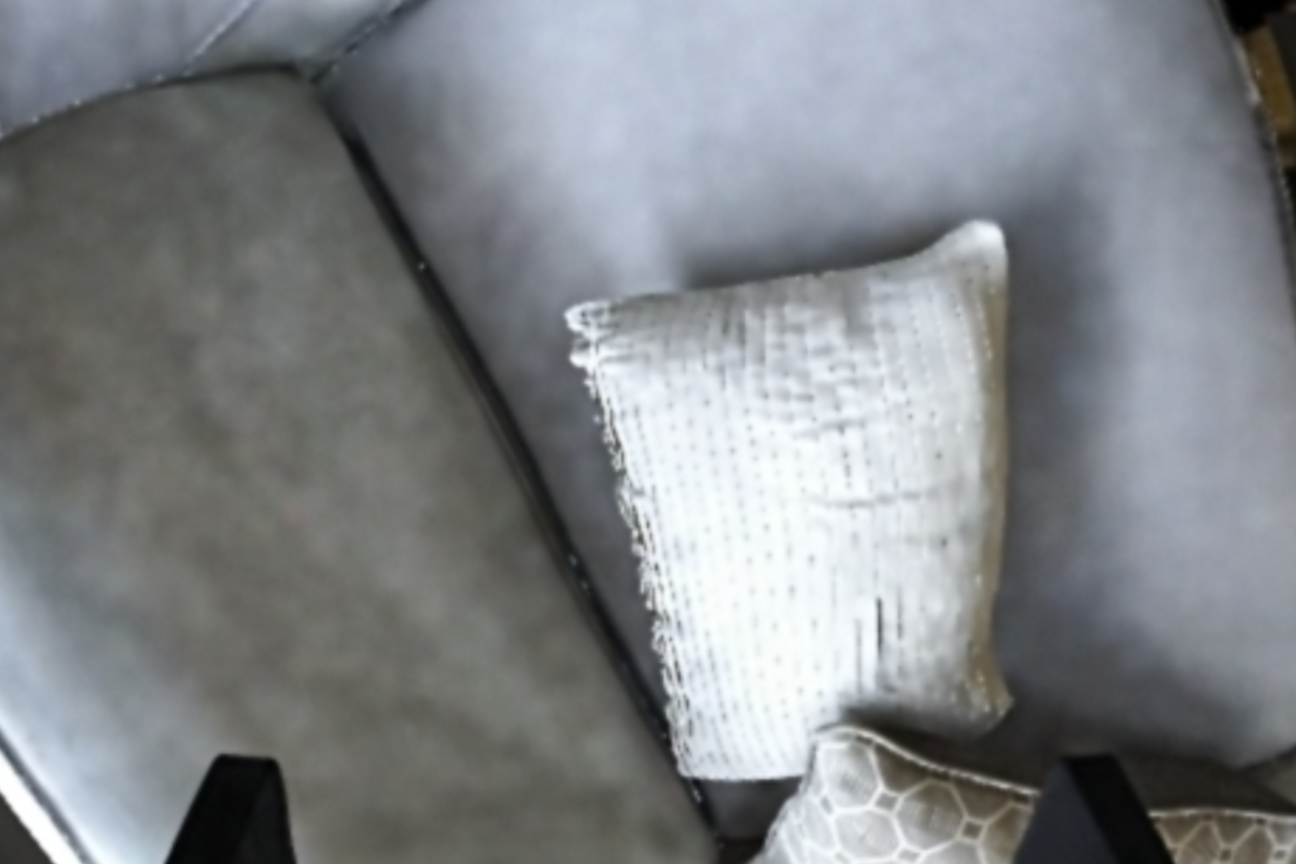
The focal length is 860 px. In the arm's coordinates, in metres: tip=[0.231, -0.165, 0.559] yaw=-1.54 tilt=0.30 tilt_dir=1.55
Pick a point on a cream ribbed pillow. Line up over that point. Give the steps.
Cream ribbed pillow: pixel (828, 484)
Going straight down, the gripper lands at: (874, 199)
Gap right in the picture ≈ -0.006 m
Gap up in the picture ≈ -0.140 m
Picture right, in the arm's axes = (cos(yaw), sin(yaw)) = (cos(-1.54), sin(-1.54)) = (0.031, -1.000)
Picture up, in the arm's axes = (-sin(yaw), cos(yaw)) = (1.000, 0.031)
Move = gap right · picture right + gap up · picture up = -0.006 · (0.031, -1.000) + (-0.140) · (1.000, 0.031) = (-0.140, 0.002) m
Target = tip + move = (0.231, -0.165) + (-0.140, 0.002) = (0.091, -0.163) m
Length of the move = √((-0.140)² + 0.002²) = 0.140 m
Lined up before moving (within 0.02 m)? 0.140 ≥ 0.02, so no
